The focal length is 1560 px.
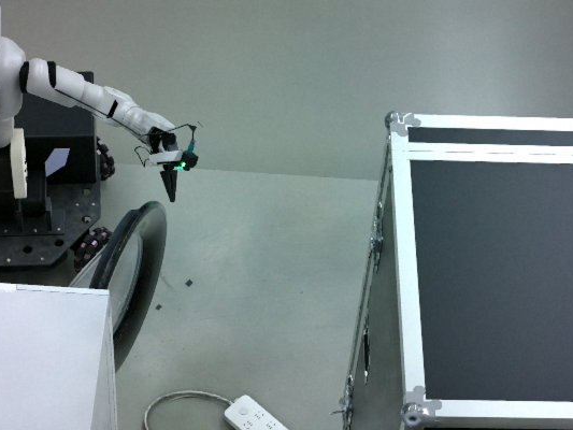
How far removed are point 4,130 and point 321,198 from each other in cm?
107.4

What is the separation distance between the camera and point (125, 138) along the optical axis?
476.9cm

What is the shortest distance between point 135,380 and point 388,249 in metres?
1.303

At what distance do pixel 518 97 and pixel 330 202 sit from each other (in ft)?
2.502

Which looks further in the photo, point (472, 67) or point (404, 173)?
point (472, 67)

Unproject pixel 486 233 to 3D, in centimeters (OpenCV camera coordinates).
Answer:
(38.6, 3.6, 302.1)

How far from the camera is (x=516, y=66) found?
16.601 ft

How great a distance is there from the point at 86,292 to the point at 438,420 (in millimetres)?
937

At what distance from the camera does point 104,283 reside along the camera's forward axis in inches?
141.45

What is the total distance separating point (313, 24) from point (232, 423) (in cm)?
155.0

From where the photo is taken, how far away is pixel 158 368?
4.261 metres

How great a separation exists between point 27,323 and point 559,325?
3.703ft

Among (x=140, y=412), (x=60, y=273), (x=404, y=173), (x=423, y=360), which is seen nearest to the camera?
(x=423, y=360)

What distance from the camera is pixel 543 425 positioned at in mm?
2785

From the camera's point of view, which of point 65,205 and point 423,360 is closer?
point 423,360

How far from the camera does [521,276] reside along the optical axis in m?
2.961

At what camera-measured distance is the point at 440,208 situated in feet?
10.019

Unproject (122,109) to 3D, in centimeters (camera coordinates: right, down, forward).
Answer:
(-41.3, -26.6, 393.1)

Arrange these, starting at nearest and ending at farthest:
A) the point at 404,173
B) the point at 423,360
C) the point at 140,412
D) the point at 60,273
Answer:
the point at 423,360 < the point at 404,173 < the point at 140,412 < the point at 60,273

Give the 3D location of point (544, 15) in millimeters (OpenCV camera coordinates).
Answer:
(860, -665, 5215)

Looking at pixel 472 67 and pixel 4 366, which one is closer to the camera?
pixel 4 366

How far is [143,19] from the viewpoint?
5.091 meters

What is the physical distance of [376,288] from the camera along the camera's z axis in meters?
3.343
